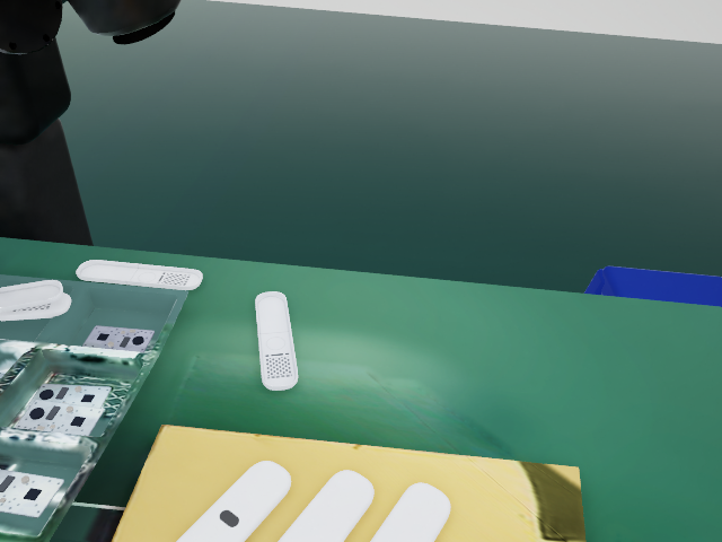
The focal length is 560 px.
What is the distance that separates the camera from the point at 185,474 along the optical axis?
0.458 meters

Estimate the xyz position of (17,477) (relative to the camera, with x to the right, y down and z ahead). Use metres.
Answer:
(-0.275, 0.165, 0.449)

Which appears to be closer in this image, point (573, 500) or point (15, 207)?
point (573, 500)

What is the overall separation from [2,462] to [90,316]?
0.196m

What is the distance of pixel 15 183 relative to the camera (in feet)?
2.575

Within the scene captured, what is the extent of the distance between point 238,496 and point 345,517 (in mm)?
86

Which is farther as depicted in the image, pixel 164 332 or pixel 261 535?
pixel 164 332

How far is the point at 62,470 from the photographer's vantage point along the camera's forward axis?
0.459 m

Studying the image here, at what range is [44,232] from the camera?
0.844 m

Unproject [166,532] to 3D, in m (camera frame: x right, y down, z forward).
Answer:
(-0.145, 0.195, 0.419)

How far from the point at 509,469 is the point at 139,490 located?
1.000 ft

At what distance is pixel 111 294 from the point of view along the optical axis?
24.89 inches

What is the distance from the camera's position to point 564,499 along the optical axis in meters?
0.462

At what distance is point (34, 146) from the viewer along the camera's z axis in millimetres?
792

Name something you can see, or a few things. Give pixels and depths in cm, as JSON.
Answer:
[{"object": "white remote case", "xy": [272, 352], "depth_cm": 60.0}, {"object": "tan cardboard sheet", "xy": [193, 454], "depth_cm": 47.4}, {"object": "circuit board", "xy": [32, 489], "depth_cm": 44.0}, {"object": "white remote back cover", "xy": [340, 504], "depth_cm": 44.0}]

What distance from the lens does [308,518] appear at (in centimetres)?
42.8

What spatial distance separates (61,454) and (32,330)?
202 millimetres
